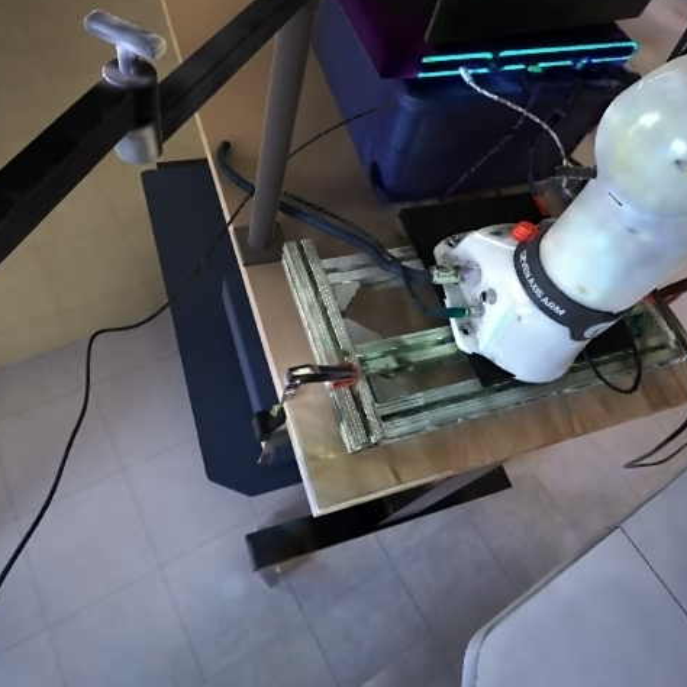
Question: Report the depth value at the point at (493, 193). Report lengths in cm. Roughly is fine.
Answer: 88

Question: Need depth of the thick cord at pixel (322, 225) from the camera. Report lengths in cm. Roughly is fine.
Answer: 70

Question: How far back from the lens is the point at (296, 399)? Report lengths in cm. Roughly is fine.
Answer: 64

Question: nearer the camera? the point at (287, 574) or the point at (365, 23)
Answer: point at (365, 23)

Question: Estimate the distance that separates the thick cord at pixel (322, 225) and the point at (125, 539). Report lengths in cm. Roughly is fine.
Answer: 87

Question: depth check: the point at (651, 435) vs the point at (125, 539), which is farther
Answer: point at (651, 435)

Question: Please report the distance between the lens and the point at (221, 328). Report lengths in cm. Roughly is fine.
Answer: 131

